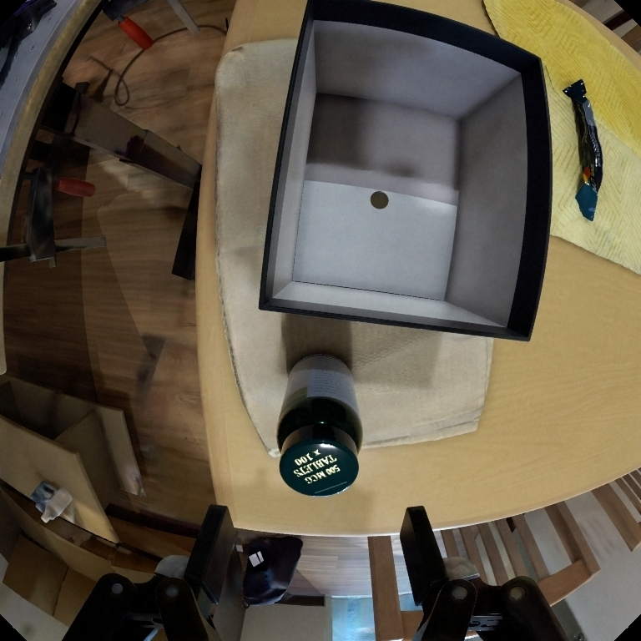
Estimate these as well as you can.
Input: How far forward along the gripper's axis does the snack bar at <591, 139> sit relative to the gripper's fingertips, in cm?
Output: About 11 cm
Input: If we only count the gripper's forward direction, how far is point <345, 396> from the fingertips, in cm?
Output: About 7 cm
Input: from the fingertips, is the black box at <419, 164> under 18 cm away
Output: No
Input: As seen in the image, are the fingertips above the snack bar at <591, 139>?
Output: No
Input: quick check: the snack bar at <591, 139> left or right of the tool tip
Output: Right
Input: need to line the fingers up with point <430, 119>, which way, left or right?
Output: Right
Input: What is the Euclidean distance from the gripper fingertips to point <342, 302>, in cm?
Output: About 10 cm
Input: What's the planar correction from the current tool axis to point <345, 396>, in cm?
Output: Right by 2 cm and up by 2 cm
